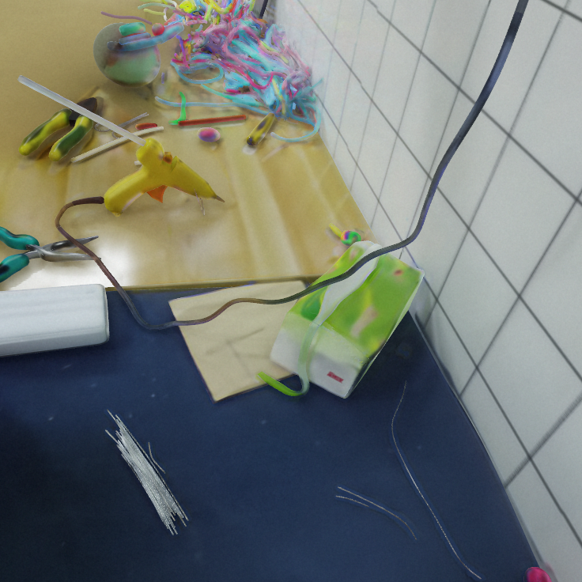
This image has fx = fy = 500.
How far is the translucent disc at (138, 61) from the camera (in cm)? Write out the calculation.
Physical size ≈ 10.9 cm
Edge pixels: (138, 22), (138, 87)
Size in pixels = 87 - 22 = 65 px
Depth = focal length * physical size / size in pixels = 500 * 10.9 / 65 = 83.8 cm
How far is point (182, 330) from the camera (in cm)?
53.2
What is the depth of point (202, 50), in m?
1.11
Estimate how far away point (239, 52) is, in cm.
109.4
